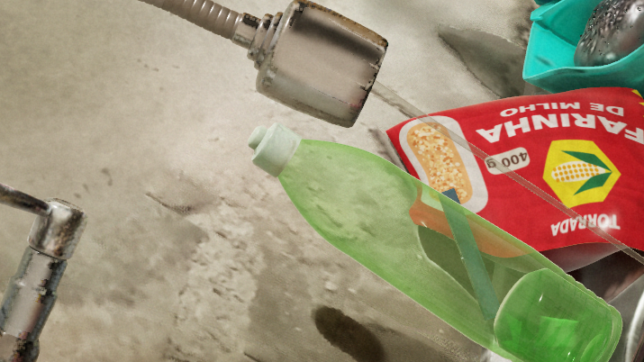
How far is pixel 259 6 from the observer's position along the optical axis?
4.388 feet

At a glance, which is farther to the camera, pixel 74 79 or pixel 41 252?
pixel 74 79

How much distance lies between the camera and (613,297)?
1.174m

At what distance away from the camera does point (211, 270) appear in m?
1.139

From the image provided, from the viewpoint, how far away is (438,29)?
4.739 feet

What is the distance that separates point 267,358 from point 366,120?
25.8cm

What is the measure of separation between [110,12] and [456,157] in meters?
0.246

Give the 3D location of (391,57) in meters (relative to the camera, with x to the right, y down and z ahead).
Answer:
(0.050, -0.090, 1.387)

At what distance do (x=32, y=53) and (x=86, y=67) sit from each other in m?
0.037

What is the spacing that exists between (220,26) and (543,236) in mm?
370

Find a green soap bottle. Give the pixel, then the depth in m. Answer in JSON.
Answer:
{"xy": [357, 220], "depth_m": 1.092}

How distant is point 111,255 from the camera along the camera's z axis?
110.2 centimetres

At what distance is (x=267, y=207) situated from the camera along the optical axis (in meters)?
1.203

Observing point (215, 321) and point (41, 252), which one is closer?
point (41, 252)

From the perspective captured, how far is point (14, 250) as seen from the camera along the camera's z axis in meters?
1.062

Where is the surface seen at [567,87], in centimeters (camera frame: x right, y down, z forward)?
(16.8, -6.4, 130.9)

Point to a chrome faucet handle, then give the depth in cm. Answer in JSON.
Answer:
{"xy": [58, 234], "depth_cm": 90.7}

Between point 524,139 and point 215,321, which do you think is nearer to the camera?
point 215,321

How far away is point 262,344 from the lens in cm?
112.3
